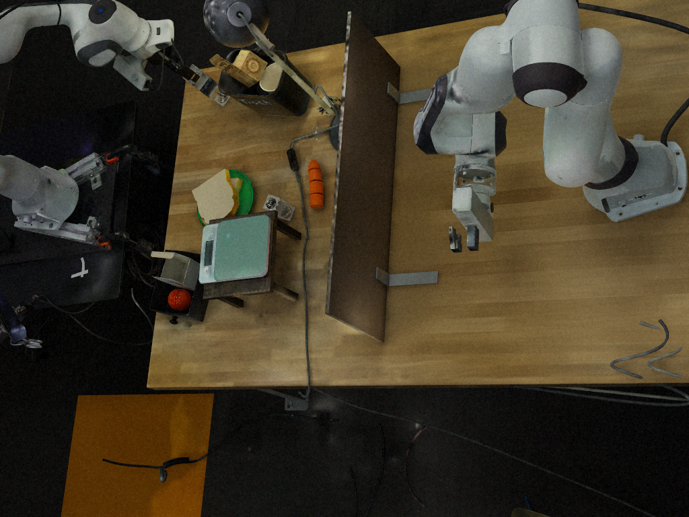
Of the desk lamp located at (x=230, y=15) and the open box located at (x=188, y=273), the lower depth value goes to the desk lamp.
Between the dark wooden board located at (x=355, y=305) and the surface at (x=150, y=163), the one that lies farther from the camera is the surface at (x=150, y=163).
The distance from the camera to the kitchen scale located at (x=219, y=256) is 2.5 m.
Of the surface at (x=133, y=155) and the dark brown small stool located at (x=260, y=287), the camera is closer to the dark brown small stool located at (x=260, y=287).
